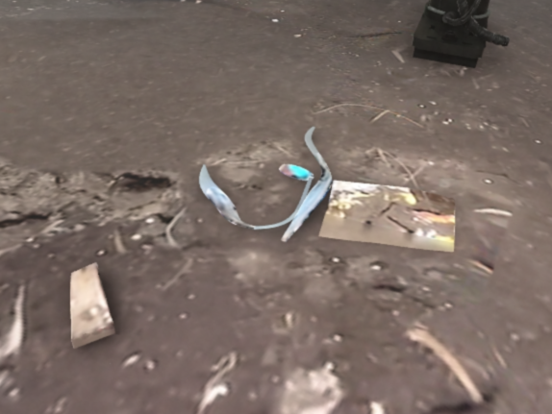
estimated depth of the small beige block at pixel <86, 314>:
24.0cm.
the flat rectangular card at pixel <366, 218> z-depth:
31.1cm.
the pale blue curved strip at pixel <315, 198> range from camera:
32.4cm.
nearer the camera, point <490, 376> or point <20, 171>:
Point <490, 376>.
farther item, point <90, 274> vs point <321, 26>:
Point <321, 26>.
